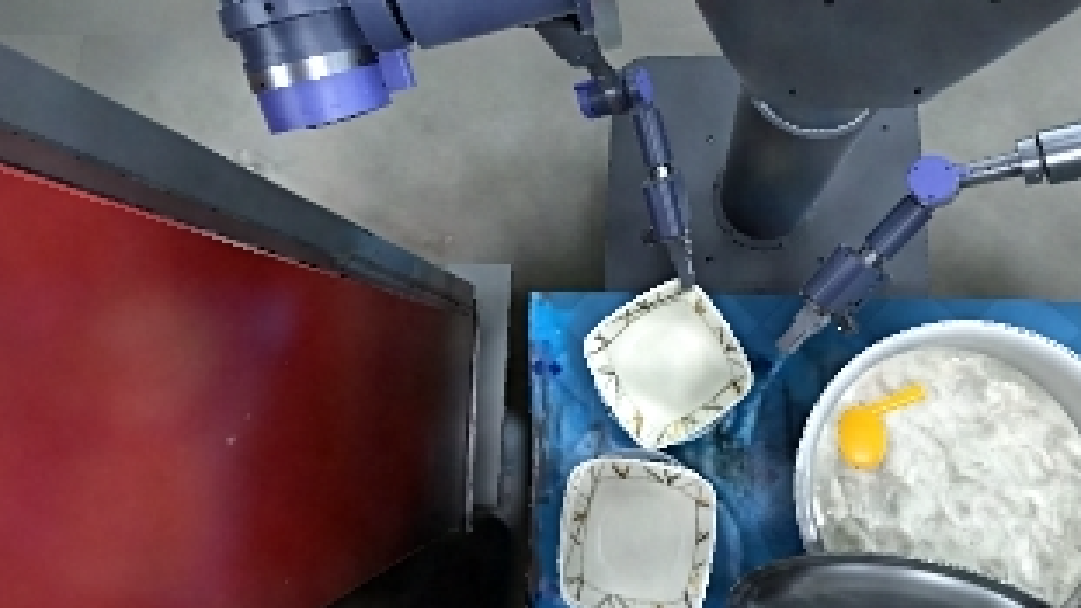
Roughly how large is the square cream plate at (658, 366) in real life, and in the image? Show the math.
Physical size: about 22.0 cm
Opposite edges: (631, 302), (705, 426)
Size in pixels = sqrt((705 - 631)^2 + (426 - 302)^2) = 144 px
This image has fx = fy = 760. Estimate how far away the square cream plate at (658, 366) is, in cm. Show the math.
Distance from the camera = focal length * physical size / size in pixels = 760 * 22.0 / 144 = 116.1 cm
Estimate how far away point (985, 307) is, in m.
1.21
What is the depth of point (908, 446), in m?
1.06
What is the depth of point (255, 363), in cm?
83.7
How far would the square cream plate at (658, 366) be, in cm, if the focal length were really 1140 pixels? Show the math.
Distance from the camera = focal length * physical size / size in pixels = 1140 * 22.0 / 144 = 174.2 cm
